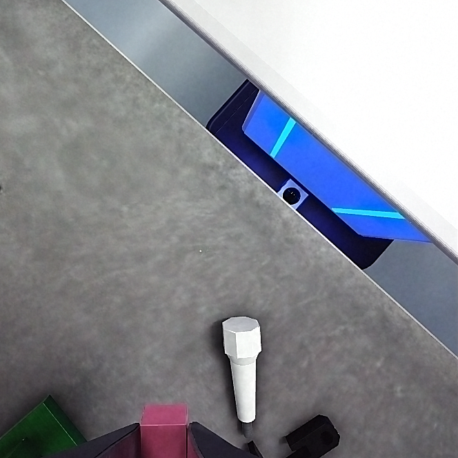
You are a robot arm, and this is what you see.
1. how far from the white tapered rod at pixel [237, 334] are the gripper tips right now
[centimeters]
8.3 cm
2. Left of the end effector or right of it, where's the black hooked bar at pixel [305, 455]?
right
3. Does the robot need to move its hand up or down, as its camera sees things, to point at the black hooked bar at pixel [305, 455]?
down
